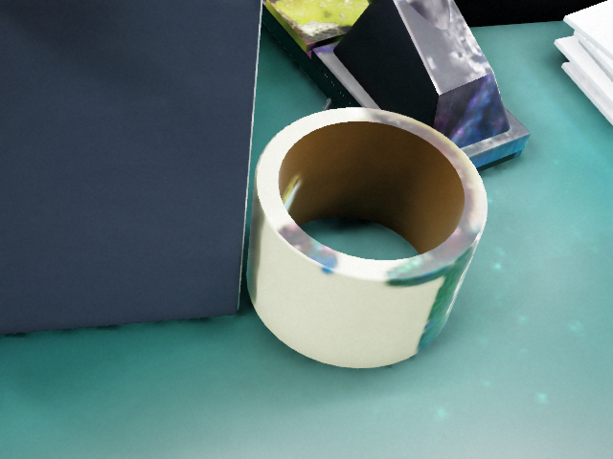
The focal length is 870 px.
Give the range difference of the point at (345, 26) relative to the point at (45, 401). [m] 0.139m
The white panel located at (585, 42) or the point at (514, 285): which one is nearer the camera? The point at (514, 285)
Please report the distance between the lens and the point at (248, 82). [m] 0.270m
Compute the depth of the point at (354, 434) in camera coordinates. [m] 0.341m
Please tell me whether the point at (271, 185) or the point at (578, 92) is farther from the camera. The point at (578, 92)
Using depth, how far is the point at (271, 185) from the white panel located at (585, 42)? [m] 0.236m
